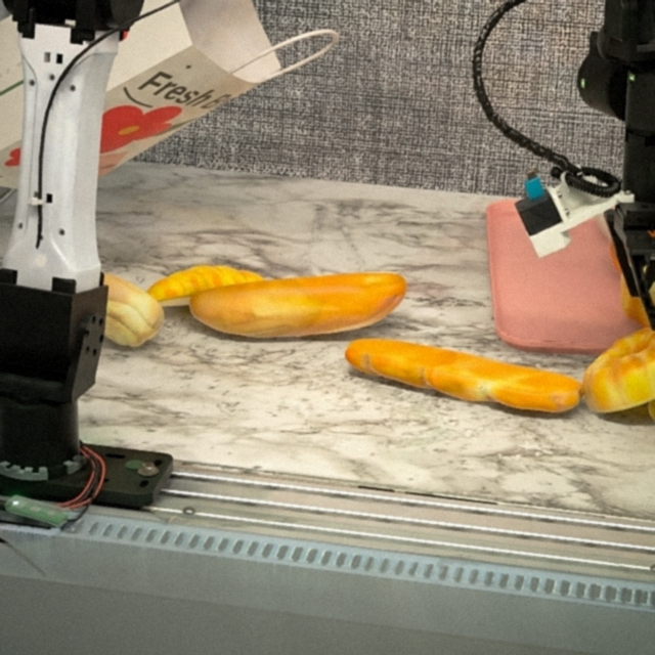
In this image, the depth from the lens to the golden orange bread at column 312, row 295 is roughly 1.72 metres.
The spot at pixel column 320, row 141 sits 2.21 metres from the camera.
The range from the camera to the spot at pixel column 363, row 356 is 1.67 metres.
